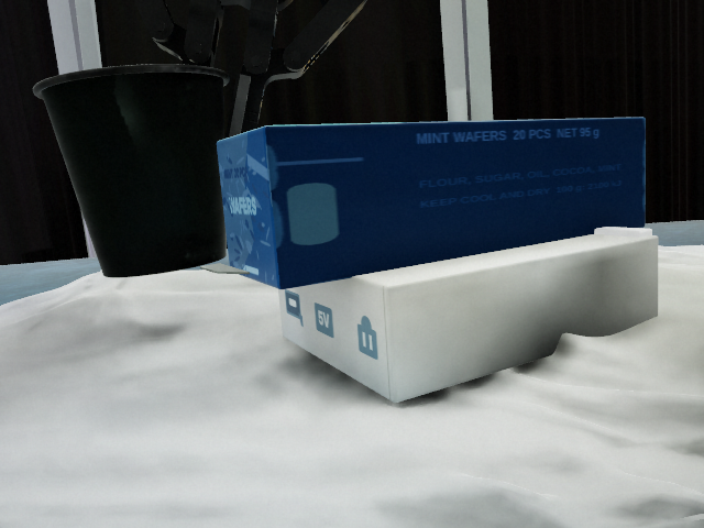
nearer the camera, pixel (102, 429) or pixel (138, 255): Pixel (102, 429)
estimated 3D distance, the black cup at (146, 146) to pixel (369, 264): 4.8 inches
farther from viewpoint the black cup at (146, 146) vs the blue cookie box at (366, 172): The black cup
